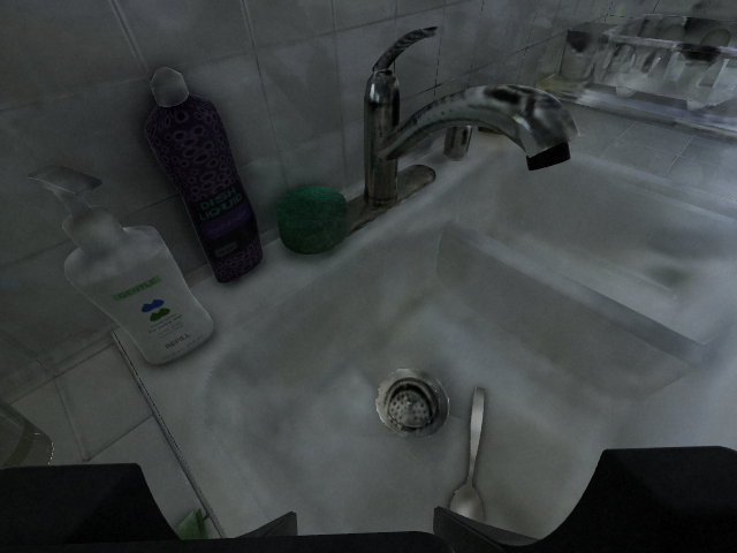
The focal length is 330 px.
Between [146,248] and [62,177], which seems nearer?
[62,177]

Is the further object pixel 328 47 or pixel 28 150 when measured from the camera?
pixel 328 47

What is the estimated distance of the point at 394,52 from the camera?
36.7 centimetres

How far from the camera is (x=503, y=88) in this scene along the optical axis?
27.0 centimetres

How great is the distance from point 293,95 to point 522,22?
0.57m

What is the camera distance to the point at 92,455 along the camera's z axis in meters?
0.29

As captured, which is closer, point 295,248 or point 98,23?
point 98,23

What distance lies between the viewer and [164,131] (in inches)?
11.69

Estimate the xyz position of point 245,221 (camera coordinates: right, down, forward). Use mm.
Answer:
(-147, -66, 398)

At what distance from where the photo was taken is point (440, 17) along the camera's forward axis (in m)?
0.51

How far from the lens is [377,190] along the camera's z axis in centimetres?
50.2

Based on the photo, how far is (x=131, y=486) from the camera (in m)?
0.04

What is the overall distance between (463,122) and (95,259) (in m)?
0.34

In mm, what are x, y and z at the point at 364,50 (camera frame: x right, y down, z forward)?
(-5, -303, 444)

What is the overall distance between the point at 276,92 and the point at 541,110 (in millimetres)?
290

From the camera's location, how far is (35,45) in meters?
0.24

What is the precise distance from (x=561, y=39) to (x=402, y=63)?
62.3 cm
